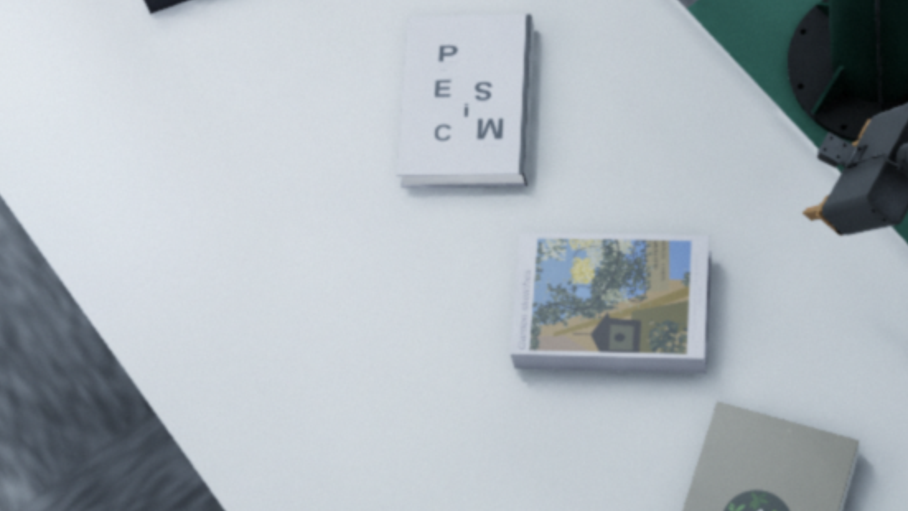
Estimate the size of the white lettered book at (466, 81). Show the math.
True span ≈ 21.9 cm
Opposite edges: (462, 187), (469, 15)
Apparent span = √((469 - 462)² + (187 - 15)²) = 172 px
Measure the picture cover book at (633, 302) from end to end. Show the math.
True span ≈ 22.2 cm
Opposite edges: (514, 299), (710, 304)
Apparent span = √((710 - 514)² + (304 - 299)²) = 196 px
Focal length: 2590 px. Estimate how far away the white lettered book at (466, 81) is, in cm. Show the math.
Distance = focal length · true span / apparent span = 2590 · 21.9 / 172 = 329.8 cm
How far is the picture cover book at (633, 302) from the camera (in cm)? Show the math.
Distance = focal length · true span / apparent span = 2590 · 22.2 / 196 = 293.4 cm
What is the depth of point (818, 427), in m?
2.870
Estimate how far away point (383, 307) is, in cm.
302.1
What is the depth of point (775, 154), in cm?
304.5
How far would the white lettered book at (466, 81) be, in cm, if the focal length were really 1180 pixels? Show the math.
Distance = focal length · true span / apparent span = 1180 · 21.9 / 172 = 150.2 cm
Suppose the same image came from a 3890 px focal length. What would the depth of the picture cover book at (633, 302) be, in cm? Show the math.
Distance = focal length · true span / apparent span = 3890 · 22.2 / 196 = 440.6 cm
